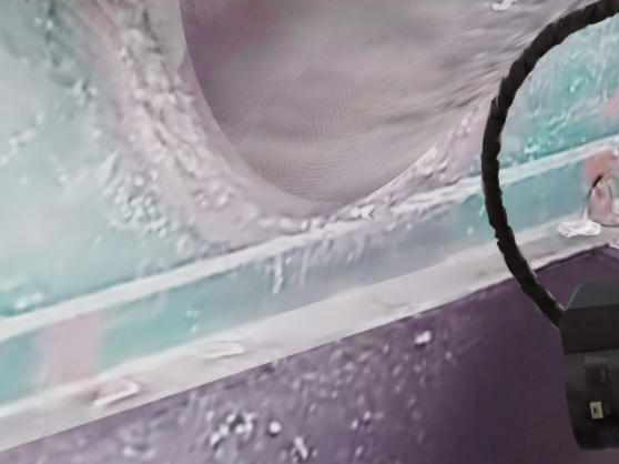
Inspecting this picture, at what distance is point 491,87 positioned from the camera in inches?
37.20

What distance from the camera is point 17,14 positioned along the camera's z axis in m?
0.890

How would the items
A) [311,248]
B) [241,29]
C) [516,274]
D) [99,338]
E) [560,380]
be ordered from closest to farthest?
[516,274]
[241,29]
[99,338]
[311,248]
[560,380]

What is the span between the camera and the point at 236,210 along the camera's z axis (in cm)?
101.2

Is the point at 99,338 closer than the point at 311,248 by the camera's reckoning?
Yes

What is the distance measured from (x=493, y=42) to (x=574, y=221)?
327mm

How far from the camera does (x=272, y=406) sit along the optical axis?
3.901 feet

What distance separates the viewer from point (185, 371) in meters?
0.979

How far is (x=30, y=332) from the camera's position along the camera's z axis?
0.943m

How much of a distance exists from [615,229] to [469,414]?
7.01 inches

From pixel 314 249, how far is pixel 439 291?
87 mm

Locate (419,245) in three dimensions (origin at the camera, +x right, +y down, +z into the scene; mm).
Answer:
(69, 9, 1104)

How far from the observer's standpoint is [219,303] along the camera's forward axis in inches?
40.05

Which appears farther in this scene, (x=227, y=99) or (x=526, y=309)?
(x=526, y=309)

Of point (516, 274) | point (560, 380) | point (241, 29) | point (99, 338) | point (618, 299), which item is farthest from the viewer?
point (560, 380)

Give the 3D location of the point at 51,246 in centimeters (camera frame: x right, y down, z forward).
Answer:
(-13.6, 0.8, 94.2)

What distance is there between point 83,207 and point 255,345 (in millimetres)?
134

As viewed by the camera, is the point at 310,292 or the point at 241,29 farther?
the point at 310,292

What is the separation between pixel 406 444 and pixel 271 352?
0.267 meters

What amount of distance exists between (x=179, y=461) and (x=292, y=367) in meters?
0.097

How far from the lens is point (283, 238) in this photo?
104.0 centimetres

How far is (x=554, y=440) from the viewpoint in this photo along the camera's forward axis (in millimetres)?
1251

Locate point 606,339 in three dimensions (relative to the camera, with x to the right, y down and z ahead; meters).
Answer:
(0.126, 0.046, 0.749)
